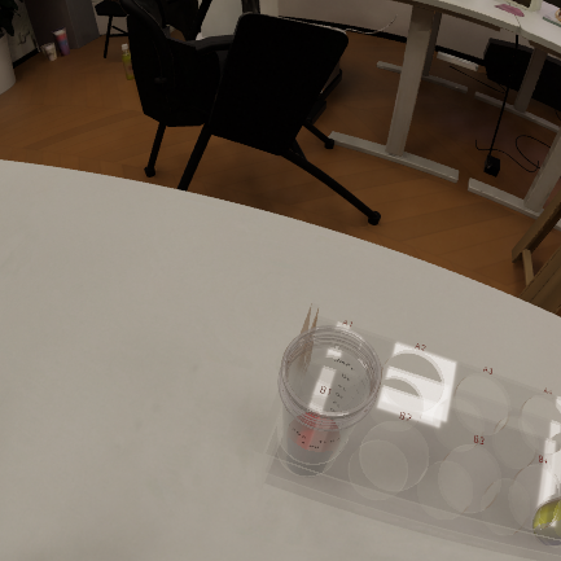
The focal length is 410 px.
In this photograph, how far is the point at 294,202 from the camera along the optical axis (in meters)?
1.360

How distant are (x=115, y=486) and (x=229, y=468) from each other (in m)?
0.068

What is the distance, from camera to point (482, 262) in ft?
4.039

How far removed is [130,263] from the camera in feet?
0.981

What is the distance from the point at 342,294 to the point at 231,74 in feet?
2.143

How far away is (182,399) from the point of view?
23.3cm

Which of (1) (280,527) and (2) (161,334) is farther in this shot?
(2) (161,334)

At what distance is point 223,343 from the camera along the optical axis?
0.258 metres

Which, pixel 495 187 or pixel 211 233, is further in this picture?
pixel 495 187

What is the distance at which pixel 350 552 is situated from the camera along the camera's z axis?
180 mm

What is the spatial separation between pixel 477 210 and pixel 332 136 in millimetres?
624

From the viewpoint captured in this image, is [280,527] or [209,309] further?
[209,309]

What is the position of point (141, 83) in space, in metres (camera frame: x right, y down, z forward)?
(-0.279, -0.422, 0.768)

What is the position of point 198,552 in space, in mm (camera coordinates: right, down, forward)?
(-42, 141, 178)

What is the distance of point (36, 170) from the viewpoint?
0.386 meters

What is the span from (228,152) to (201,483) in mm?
1483

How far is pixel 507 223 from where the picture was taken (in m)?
1.360
